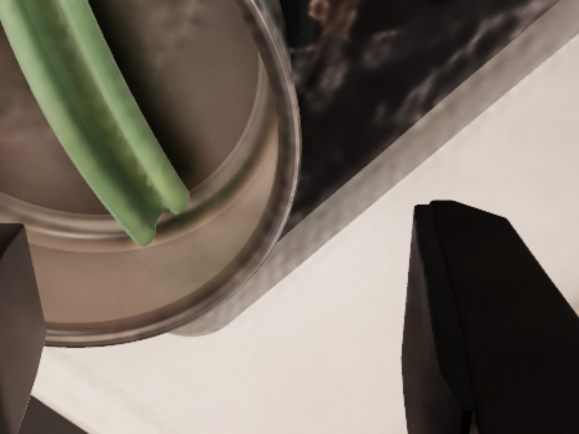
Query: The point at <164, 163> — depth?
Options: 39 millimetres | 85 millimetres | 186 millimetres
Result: 186 millimetres
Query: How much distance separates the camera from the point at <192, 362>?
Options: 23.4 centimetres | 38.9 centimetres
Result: 23.4 centimetres
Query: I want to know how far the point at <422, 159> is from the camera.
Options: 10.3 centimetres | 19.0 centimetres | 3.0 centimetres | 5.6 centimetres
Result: 19.0 centimetres
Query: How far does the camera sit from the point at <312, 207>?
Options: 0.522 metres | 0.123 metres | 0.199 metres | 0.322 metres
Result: 0.199 metres
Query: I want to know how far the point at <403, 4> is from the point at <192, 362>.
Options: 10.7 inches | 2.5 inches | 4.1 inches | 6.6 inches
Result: 4.1 inches
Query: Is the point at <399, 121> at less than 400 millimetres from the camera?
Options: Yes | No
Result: Yes
